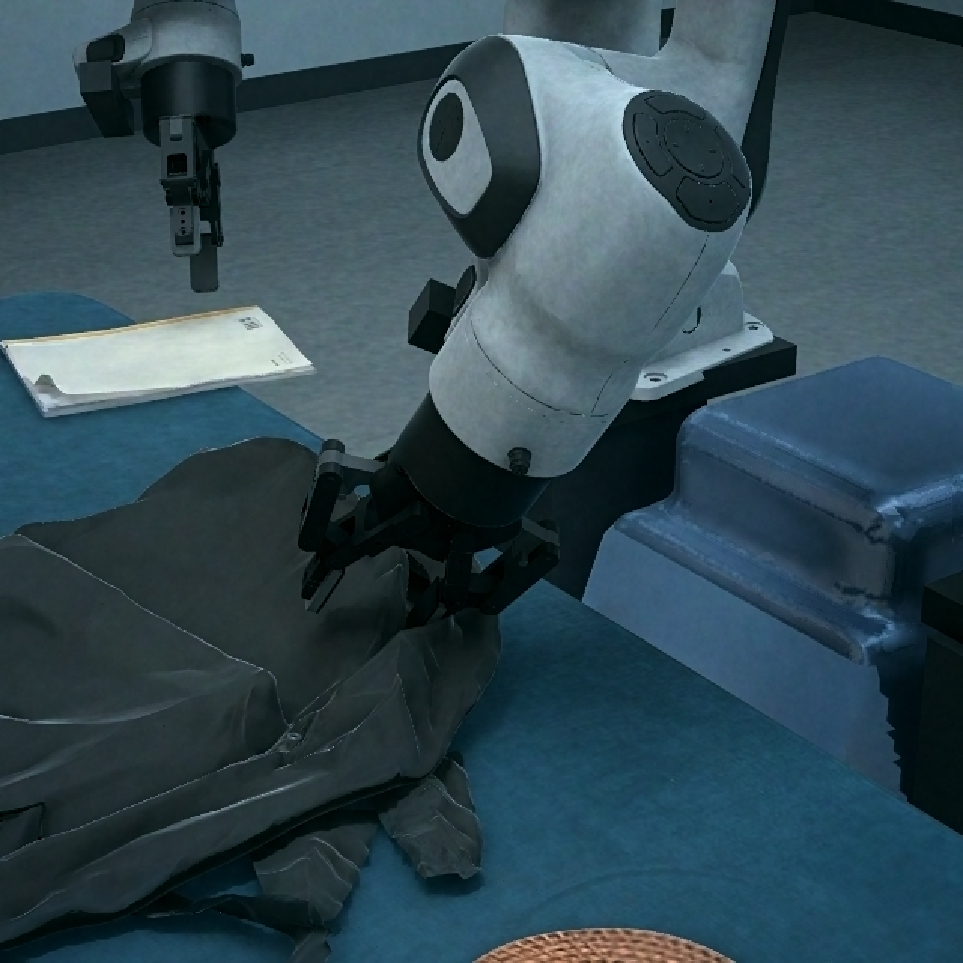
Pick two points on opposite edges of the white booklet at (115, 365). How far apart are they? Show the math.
True span ≈ 20.8 cm
Endpoints: (19, 379), (291, 342)
Span in pixels = √((291 − 19)² + (379 − 342)²) = 275 px
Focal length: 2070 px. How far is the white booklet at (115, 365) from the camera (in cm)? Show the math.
Depth = focal length × true span / span in pixels = 2070 × 20.8 / 275 = 156.6 cm
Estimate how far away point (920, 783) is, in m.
1.212
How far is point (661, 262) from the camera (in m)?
0.900
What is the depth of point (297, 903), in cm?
89.7
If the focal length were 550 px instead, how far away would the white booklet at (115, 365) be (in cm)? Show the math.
Depth = focal length × true span / span in pixels = 550 × 20.8 / 275 = 41.6 cm
